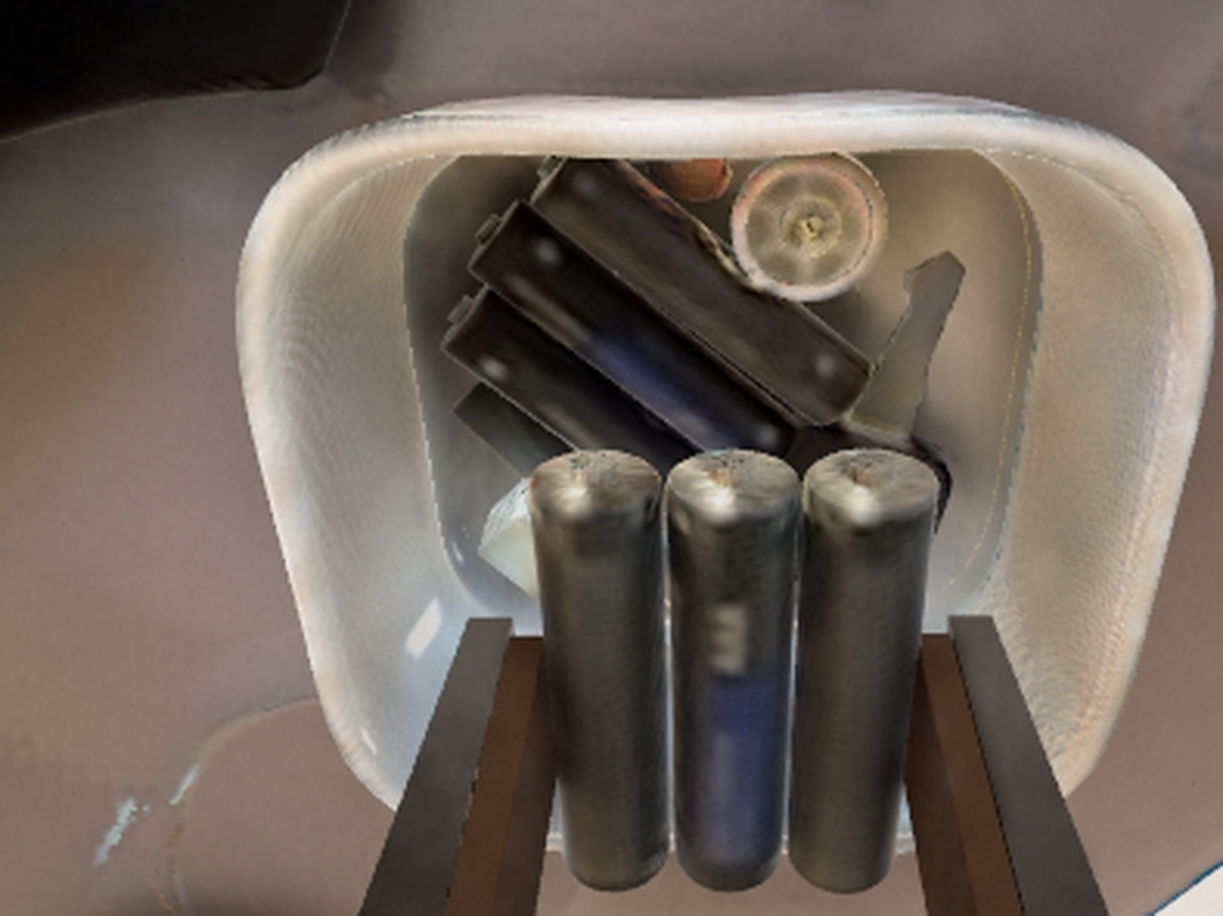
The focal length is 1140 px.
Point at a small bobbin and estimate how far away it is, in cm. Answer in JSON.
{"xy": [836, 200], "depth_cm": 12.4}
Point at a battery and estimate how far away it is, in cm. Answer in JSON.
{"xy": [833, 364], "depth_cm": 13.3}
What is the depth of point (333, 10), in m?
0.115
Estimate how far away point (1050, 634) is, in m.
0.134
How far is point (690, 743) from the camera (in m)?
0.097
